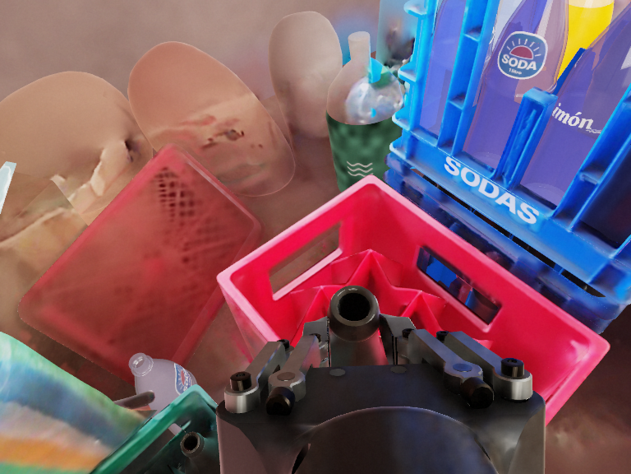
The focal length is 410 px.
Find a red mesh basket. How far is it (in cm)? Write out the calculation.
Location: (168, 265)
Endpoints: (83, 356), (230, 191)
Size in pixels = sqrt((230 - 83)^2 + (356 - 191)^2) = 221 px
Physical size ≈ 45.4 cm
Distance = focal length * physical size / size in pixels = 410 * 45.4 / 221 = 84.2 cm
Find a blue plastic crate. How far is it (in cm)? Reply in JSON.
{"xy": [507, 206], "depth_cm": 57.9}
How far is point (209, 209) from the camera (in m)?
0.936
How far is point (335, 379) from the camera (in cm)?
13.3
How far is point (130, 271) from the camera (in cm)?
79.4
